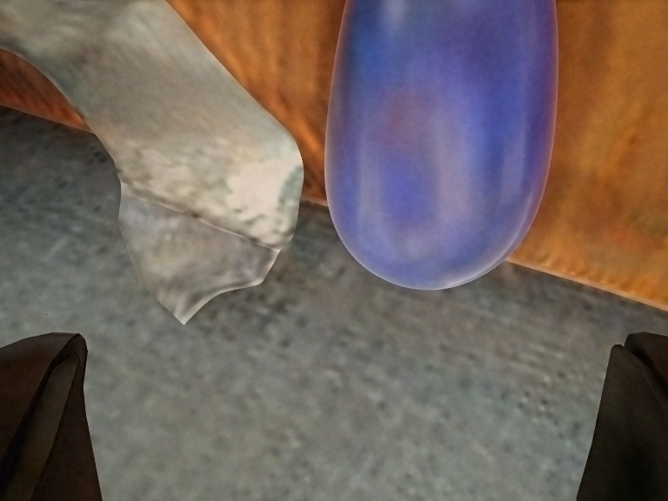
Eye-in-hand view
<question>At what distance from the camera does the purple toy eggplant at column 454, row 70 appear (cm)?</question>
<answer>~10.4 cm</answer>
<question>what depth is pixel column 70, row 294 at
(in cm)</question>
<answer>~18.8 cm</answer>
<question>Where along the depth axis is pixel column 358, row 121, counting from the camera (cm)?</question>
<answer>~11.4 cm</answer>
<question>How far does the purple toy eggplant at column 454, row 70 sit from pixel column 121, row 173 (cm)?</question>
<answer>~12.5 cm</answer>
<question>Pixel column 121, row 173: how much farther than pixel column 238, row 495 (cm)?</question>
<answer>~5.0 cm</answer>
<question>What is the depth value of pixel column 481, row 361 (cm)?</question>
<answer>~18.0 cm</answer>
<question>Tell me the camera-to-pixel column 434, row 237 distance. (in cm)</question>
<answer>~12.0 cm</answer>
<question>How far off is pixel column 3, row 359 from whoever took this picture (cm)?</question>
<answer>~6.5 cm</answer>
